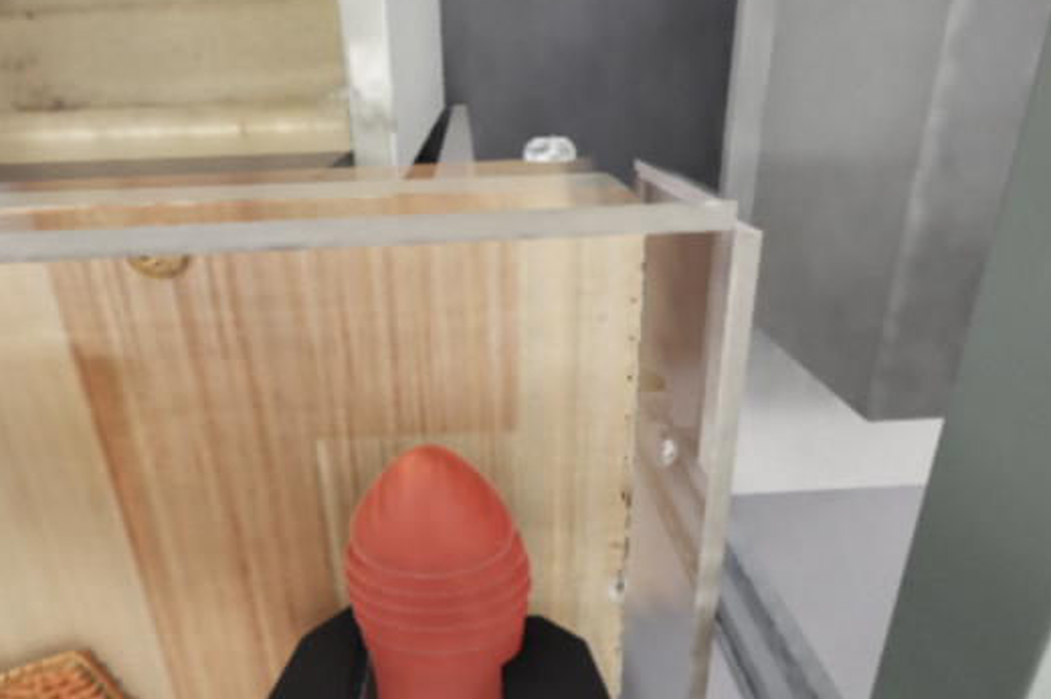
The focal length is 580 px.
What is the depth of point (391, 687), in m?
0.076
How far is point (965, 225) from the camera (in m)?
0.272
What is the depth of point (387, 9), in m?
0.137
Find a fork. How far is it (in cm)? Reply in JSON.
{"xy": [469, 558], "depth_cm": 5.7}
